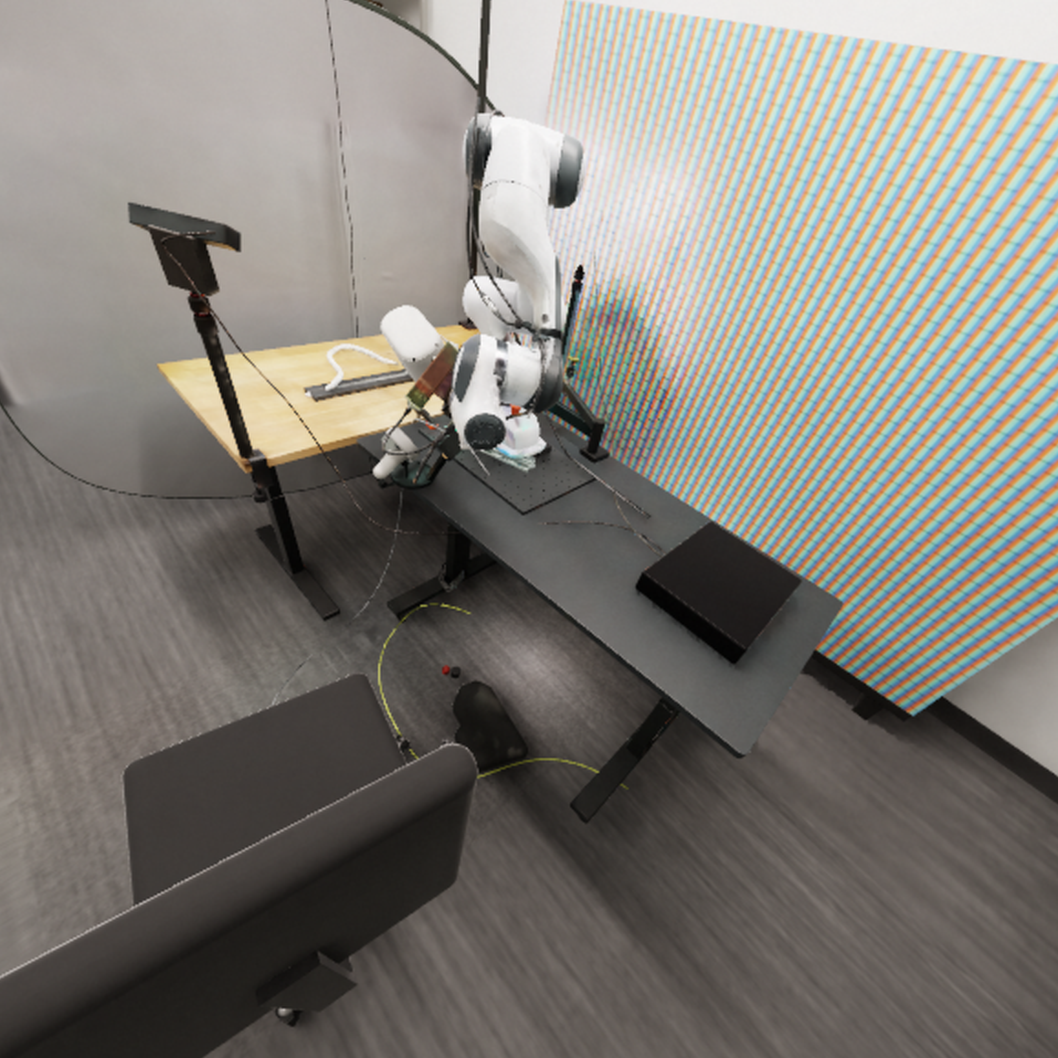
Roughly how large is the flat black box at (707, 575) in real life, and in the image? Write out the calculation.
Real size ≈ 26.8 cm
Endpoints: (672, 548), (769, 623)
Size in the image = √((769 - 672)² + (623 - 548)²) = 123 px
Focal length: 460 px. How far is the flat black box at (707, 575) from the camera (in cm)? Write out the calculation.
Distance from the camera = focal length × real size / size in the image = 460 × 26.8 / 123 = 100.2 cm
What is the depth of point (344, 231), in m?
1.644
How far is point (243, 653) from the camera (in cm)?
157.6
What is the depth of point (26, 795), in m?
1.199
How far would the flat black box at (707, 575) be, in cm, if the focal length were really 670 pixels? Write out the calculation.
Distance from the camera = focal length × real size / size in the image = 670 × 26.8 / 123 = 146.0 cm
